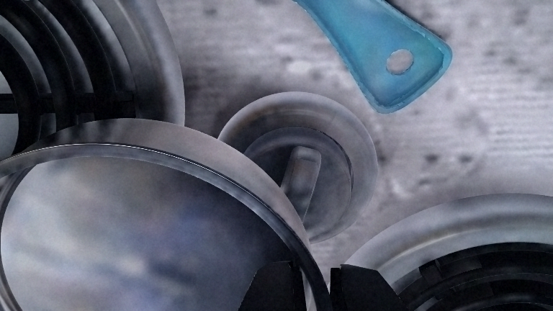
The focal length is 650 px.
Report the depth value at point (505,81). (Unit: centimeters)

About 19.7 cm.

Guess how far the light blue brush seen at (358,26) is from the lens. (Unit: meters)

It's 0.186 m away.

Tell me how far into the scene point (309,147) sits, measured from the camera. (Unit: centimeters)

19.3 cm or so.

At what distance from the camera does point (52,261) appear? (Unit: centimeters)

It's 17.2 cm away.

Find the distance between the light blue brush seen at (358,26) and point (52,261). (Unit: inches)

About 4.2 in apart.

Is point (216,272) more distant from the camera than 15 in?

no

